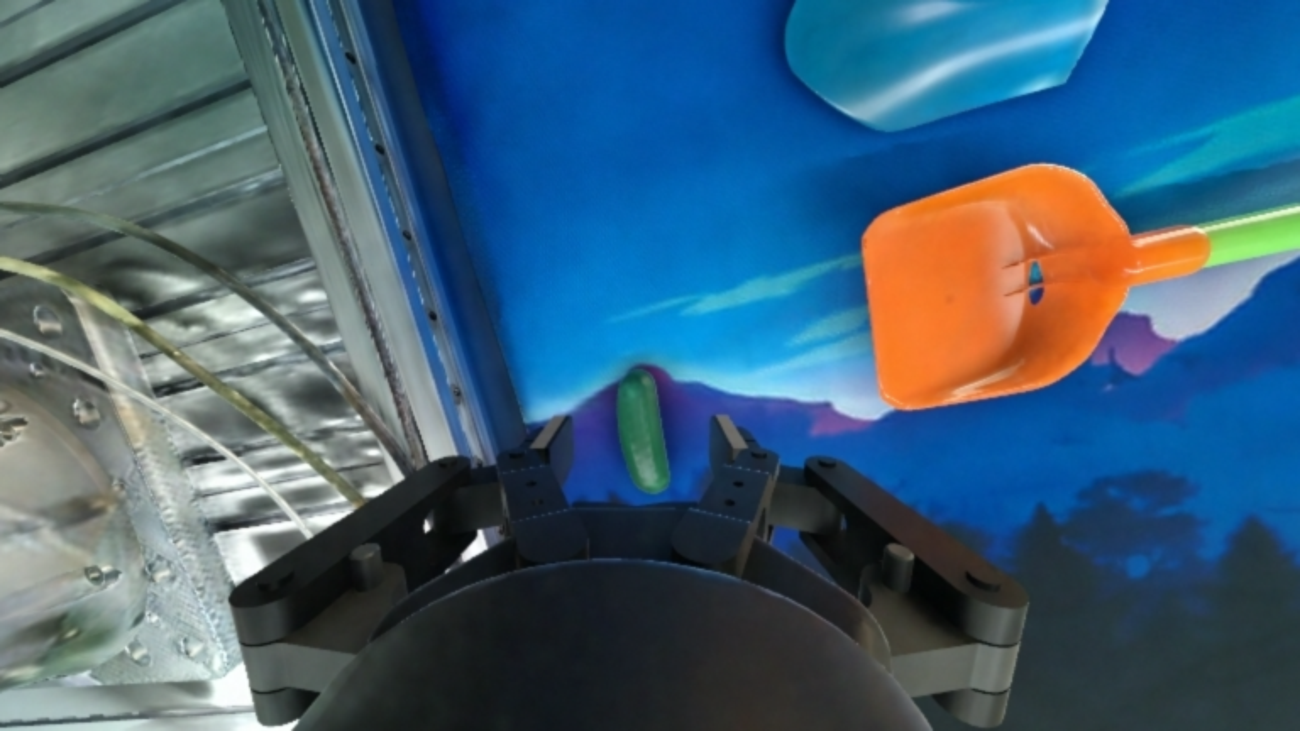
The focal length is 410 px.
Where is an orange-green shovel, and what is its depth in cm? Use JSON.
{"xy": [935, 296], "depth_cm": 19.2}
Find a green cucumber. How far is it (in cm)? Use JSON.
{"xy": [635, 388], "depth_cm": 22.7}
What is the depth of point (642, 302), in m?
0.239
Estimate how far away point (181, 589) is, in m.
0.218
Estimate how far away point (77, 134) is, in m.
0.195
